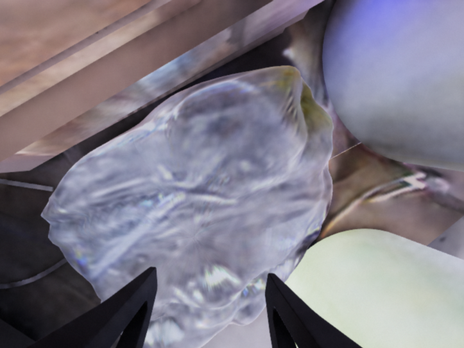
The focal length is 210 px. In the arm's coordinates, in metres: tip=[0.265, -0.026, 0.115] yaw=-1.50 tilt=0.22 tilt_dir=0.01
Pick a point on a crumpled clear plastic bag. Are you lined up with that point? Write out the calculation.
Crumpled clear plastic bag: pixel (203, 217)
Going straight down, the gripper lands at: (213, 224)
Error right in the picture ≈ -0.009 m
Error up in the picture ≈ 0.004 m
Picture right, in the arm's axes = (cos(yaw), sin(yaw)) = (cos(-1.50), sin(-1.50)) = (0.071, -0.997)
Picture up, in the arm's axes = (-sin(yaw), cos(yaw)) = (0.997, 0.071)
Move = error right · picture right + error up · picture up = -0.009 · (0.071, -0.997) + 0.004 · (0.997, 0.071) = (0.003, 0.009) m
Goal = tip + move = (0.265, -0.026) + (0.003, 0.009) = (0.268, -0.017) m
Length of the move = √(0.003² + 0.009²) = 0.009 m
Lined up (within 0.02 m)? 0.009 < 0.02, so yes
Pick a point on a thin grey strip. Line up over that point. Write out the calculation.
Thin grey strip: pixel (27, 184)
Going straight down, the gripper lands at: (213, 224)
Error right in the picture ≈ -0.241 m
Error up in the picture ≈ 0.013 m
Picture right, in the arm's axes = (cos(yaw), sin(yaw)) = (cos(-1.50), sin(-1.50)) = (0.071, -0.997)
Picture up, in the arm's axes = (-sin(yaw), cos(yaw)) = (0.997, 0.071)
Move = error right · picture right + error up · picture up = -0.241 · (0.071, -0.997) + 0.013 · (0.997, 0.071) = (-0.004, 0.241) m
Goal = tip + move = (0.265, -0.026) + (-0.004, 0.241) = (0.261, 0.215) m
Length of the move = √((-0.004)² + 0.241²) = 0.241 m
Already lined up (within 0.02 m)? 0.241 ≥ 0.02, so no
